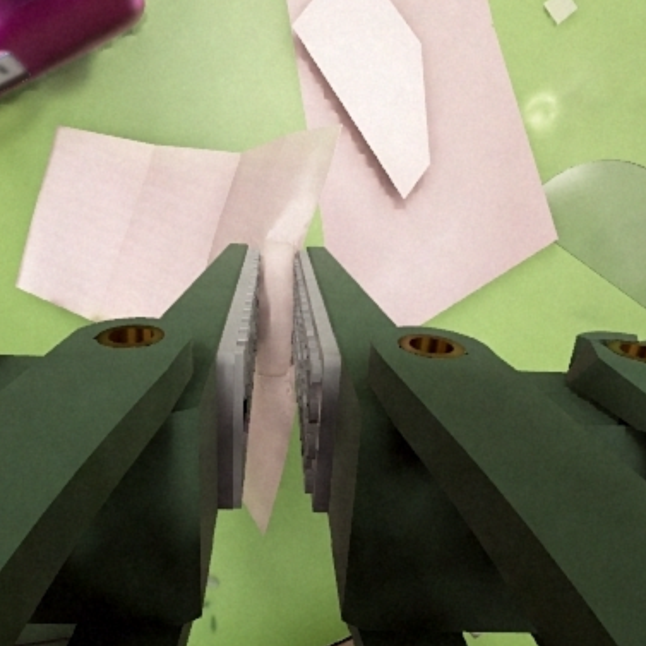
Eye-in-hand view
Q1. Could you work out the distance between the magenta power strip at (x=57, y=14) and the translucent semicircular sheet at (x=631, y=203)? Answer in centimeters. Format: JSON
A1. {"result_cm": 28.0}

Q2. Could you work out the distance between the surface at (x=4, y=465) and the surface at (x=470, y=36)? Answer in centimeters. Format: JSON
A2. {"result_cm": 27.1}

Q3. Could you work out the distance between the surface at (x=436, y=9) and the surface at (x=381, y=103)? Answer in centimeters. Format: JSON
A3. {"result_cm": 5.5}

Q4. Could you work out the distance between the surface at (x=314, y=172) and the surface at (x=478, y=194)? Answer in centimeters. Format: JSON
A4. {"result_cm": 14.4}

